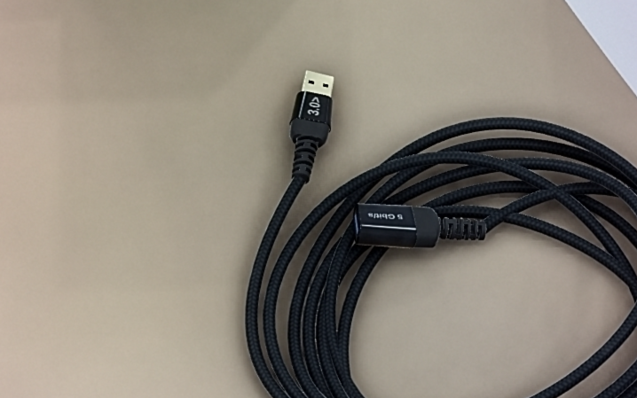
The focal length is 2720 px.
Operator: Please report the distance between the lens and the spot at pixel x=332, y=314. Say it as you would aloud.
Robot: nine hundred ninety-four millimetres
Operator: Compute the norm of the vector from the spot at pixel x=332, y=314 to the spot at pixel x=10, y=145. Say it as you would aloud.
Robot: one hundred forty-eight millimetres
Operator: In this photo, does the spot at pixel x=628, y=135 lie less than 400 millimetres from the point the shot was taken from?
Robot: nope
